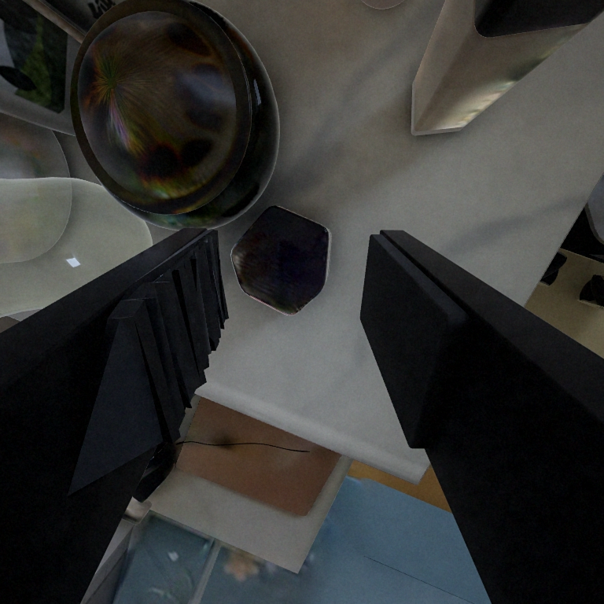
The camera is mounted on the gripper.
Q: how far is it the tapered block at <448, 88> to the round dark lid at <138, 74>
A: about 0.109 metres
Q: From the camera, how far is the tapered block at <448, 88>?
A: about 0.101 metres
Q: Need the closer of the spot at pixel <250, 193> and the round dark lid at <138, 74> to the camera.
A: the round dark lid at <138, 74>
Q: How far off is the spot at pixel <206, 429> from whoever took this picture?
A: about 0.403 metres
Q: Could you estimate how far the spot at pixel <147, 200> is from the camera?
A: about 0.130 metres
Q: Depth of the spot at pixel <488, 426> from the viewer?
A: about 0.033 metres
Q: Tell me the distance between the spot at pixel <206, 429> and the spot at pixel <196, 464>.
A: about 0.066 metres
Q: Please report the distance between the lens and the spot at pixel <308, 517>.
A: about 0.416 metres
